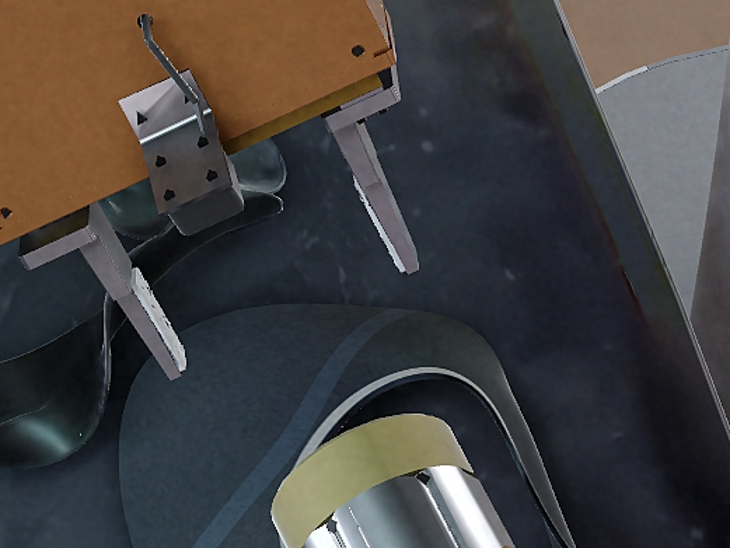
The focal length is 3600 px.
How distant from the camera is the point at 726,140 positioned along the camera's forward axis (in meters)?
1.59

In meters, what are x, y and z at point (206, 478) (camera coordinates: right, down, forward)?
(-0.061, 0.079, 1.393)

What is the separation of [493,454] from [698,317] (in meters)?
0.33

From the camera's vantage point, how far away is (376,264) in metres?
1.46

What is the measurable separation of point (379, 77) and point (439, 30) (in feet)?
0.94

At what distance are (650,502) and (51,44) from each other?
324 mm

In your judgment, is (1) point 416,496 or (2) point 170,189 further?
(2) point 170,189

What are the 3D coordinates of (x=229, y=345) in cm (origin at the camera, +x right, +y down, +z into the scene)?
(-5.4, 2.8, 142.2)

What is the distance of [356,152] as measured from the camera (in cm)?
125.3

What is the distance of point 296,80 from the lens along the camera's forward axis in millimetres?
1231

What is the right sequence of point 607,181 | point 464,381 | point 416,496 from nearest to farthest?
point 416,496, point 464,381, point 607,181

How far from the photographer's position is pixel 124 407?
142.9 centimetres

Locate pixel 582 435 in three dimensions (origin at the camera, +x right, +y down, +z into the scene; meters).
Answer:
(0.085, 0.063, 1.412)

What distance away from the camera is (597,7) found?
2.43 meters

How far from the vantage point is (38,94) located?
1228 mm

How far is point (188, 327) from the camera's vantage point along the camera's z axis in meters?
1.45

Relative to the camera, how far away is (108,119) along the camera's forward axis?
1.23 metres

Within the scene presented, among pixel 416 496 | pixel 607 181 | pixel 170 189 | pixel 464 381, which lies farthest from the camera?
pixel 607 181

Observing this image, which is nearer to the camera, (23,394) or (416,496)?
(416,496)

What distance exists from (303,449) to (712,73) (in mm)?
671

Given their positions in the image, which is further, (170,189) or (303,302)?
(303,302)

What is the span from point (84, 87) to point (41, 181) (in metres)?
0.04

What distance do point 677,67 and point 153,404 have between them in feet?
2.17
